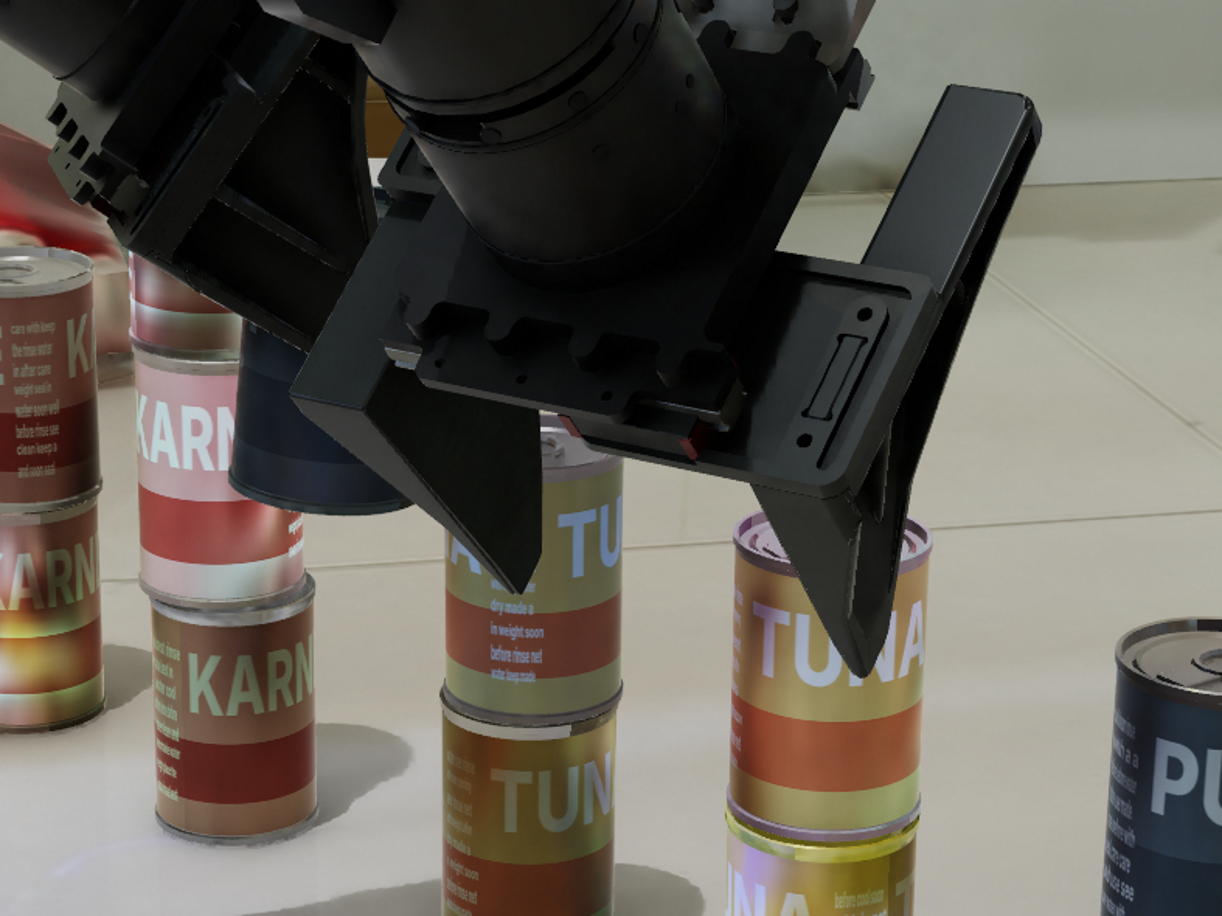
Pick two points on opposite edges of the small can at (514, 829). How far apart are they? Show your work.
Actual size: about 5.1 cm
Edges: (442, 828), (614, 831)
Size in the image = sqrt((614 - 442)^2 + (831 - 828)^2) = 172 px
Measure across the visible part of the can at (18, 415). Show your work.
Actual size: about 9.6 cm
Edges: (13, 245), (22, 512)
Size in the image = sqrt((22 - 13)^2 + (512 - 245)^2) = 267 px
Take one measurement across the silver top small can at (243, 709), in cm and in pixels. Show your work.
Actual size: about 5.2 cm
Edges: (153, 712), (315, 707)
Size in the image = sqrt((315 - 153)^2 + (712 - 707)^2) = 162 px
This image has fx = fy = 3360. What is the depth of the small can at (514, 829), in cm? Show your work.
Depth = focal length * actual size / size in the image = 3360 * 5.1 / 172 = 99.6 cm
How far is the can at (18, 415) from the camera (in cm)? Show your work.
Depth = focal length * actual size / size in the image = 3360 * 9.6 / 267 = 120.8 cm
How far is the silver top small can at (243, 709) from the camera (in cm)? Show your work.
Depth = focal length * actual size / size in the image = 3360 * 5.2 / 162 = 107.9 cm
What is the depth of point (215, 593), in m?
1.056
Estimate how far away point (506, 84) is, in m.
0.612
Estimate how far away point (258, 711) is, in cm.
106.9
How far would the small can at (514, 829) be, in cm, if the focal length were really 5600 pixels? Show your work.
Depth = focal length * actual size / size in the image = 5600 * 5.1 / 172 = 166.0 cm
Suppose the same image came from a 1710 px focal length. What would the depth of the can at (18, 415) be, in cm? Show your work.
Depth = focal length * actual size / size in the image = 1710 * 9.6 / 267 = 61.5 cm
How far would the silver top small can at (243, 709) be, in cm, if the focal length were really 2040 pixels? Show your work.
Depth = focal length * actual size / size in the image = 2040 * 5.2 / 162 = 65.5 cm
